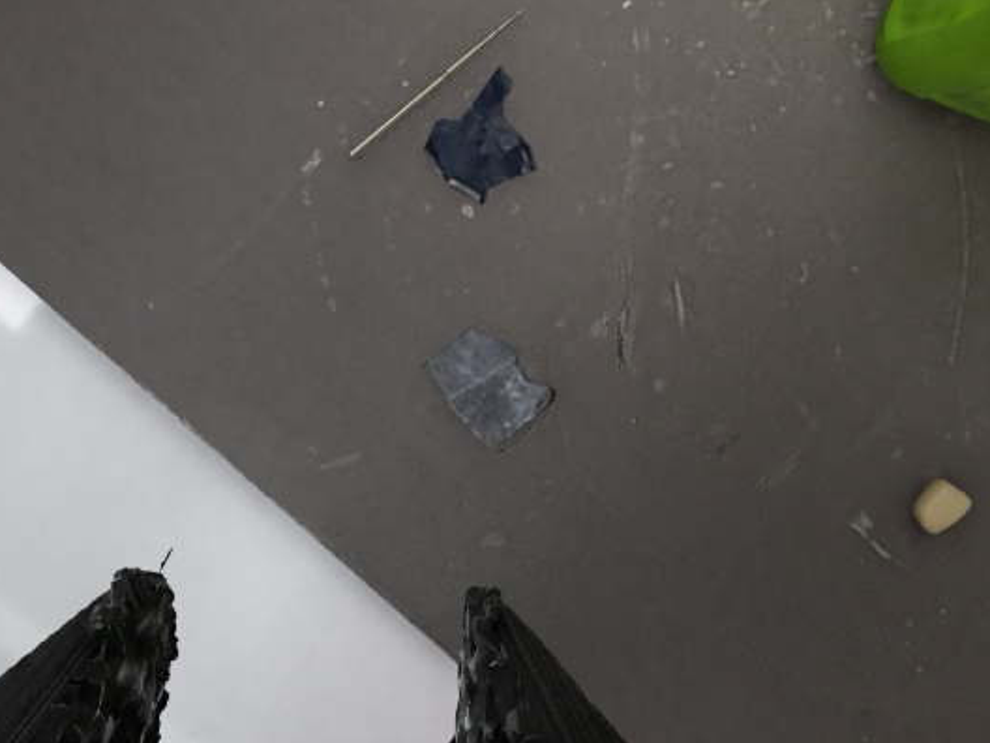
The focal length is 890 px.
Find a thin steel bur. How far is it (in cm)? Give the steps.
Location: (389, 124)
Edge pixels: (350, 155), (524, 7)
Size in pixels = √((524 − 350)² + (155 − 7)²) = 228 px
Real size ≈ 4.6 cm
Distance from the camera = focal length × real size / size in pixels = 890 × 4.6 / 228 = 18.0 cm
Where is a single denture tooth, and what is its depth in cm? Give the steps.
Location: (938, 501)
Edge pixels: (920, 525), (958, 487)
Size in pixels = √((958 − 920)² + (525 − 487)²) = 54 px
Real size ≈ 1.2 cm
Distance from the camera = focal length × real size / size in pixels = 890 × 1.2 / 54 = 19.8 cm
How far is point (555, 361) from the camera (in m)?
0.190
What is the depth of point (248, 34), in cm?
17.8
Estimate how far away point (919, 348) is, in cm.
19.4
